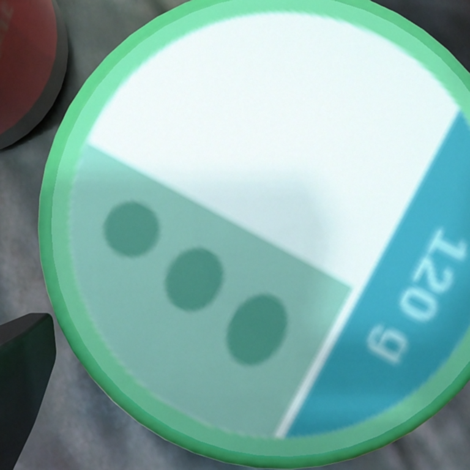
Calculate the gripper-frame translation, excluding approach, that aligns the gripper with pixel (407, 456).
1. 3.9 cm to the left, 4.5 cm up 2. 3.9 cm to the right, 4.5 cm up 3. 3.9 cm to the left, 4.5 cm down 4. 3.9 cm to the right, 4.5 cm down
4
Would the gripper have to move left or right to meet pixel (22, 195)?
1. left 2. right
1
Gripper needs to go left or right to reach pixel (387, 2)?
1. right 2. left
1
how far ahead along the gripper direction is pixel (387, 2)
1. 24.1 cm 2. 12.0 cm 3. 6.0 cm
3
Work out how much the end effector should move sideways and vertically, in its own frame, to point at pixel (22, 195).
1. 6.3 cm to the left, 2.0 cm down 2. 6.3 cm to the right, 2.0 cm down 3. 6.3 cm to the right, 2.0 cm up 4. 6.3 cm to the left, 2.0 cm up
4
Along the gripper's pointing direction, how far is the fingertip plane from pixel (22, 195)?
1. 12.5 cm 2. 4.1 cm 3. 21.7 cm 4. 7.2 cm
2
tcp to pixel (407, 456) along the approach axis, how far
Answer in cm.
1.9 cm
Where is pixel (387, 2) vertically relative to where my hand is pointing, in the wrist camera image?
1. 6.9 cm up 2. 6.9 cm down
1
